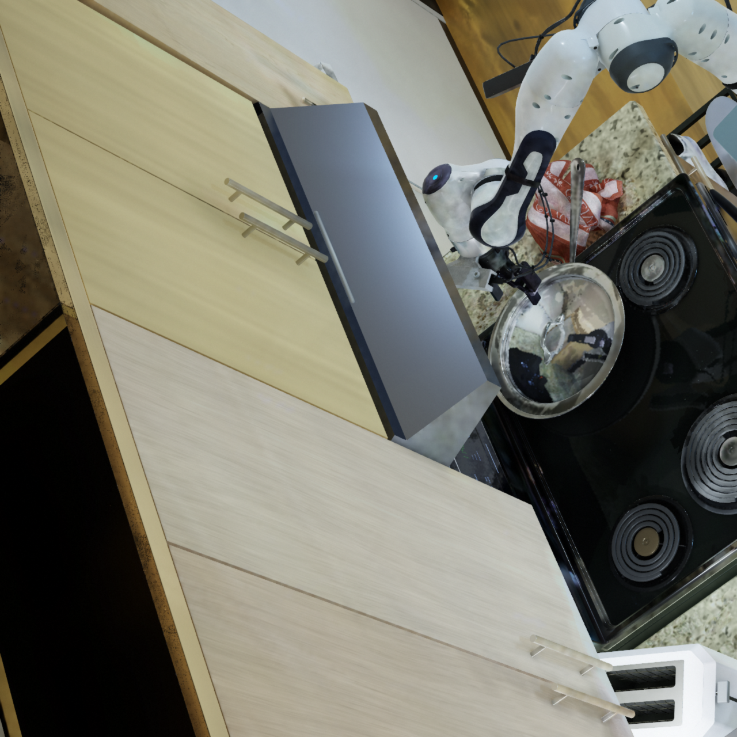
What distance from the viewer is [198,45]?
4.031 m

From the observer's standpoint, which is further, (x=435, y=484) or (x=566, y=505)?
(x=566, y=505)

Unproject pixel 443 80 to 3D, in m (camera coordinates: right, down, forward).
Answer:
(0.194, -0.750, 6.113)

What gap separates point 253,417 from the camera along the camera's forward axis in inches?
130.74

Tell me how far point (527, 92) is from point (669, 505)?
83.7 cm

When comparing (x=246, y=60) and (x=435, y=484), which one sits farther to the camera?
(x=246, y=60)

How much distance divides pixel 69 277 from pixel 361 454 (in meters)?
0.584

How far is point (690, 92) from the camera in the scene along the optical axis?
5.834 metres

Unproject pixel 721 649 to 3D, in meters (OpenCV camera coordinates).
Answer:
(0.642, 0.510, 4.268)

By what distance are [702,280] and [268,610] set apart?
1728mm

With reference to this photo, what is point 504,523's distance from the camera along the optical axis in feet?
12.346

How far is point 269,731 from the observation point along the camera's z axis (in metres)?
2.830

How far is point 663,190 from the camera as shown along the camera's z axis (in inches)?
181.02

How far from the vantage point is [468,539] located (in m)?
3.619

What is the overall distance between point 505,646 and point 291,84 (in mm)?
1261

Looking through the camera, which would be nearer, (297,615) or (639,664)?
(297,615)

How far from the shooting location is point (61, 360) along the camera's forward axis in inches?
123.59
